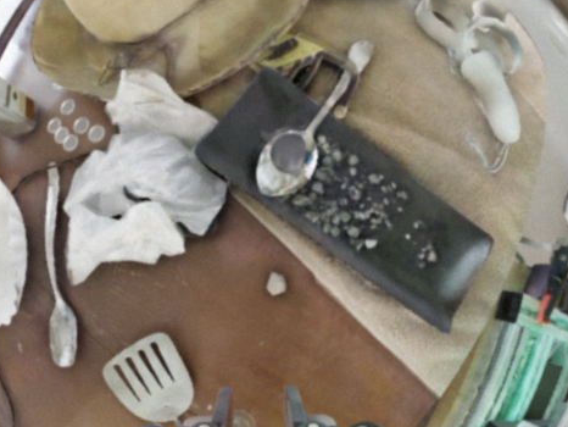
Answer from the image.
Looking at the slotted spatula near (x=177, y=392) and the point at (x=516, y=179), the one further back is the point at (x=516, y=179).
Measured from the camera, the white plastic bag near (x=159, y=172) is 20.8 cm away.
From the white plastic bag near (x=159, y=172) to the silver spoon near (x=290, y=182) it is 10.6 cm.
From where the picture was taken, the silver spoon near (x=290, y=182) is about 23.6 cm away.
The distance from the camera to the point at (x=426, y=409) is 23.0 cm.
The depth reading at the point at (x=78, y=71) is 24.2 cm.
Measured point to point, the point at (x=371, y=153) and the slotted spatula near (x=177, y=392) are 27.5 cm apart.
